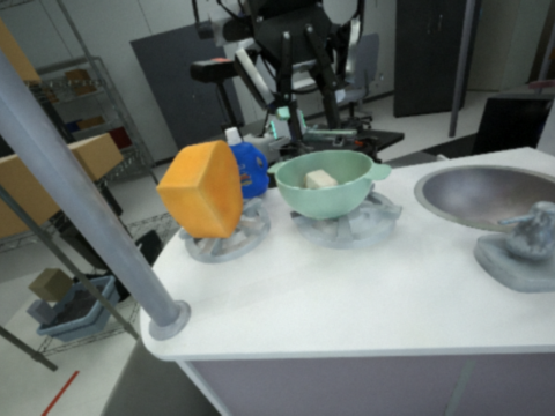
For this image, is the camera closer to point x=147, y=384 or not, when compared with the orange wedge near x=211, y=209?
nope

Which object lies further away from the lens, the light green pan near x=347, y=191 or point x=226, y=127?
point x=226, y=127

From the camera, how far is the tap knob near x=540, y=217?
18.8 cm

